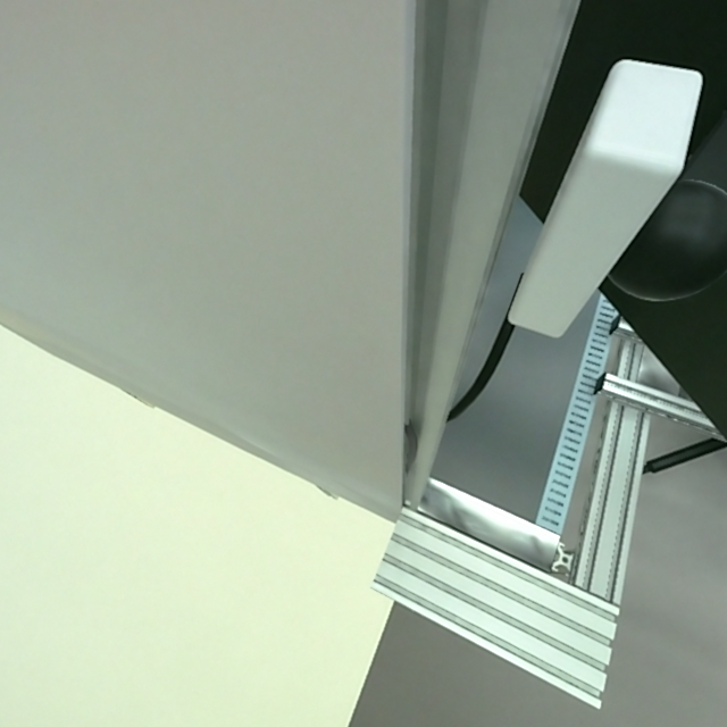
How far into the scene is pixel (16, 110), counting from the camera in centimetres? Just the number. 11.0
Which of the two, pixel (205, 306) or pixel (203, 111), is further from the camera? pixel (205, 306)
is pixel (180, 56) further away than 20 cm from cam no
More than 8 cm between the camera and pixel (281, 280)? yes
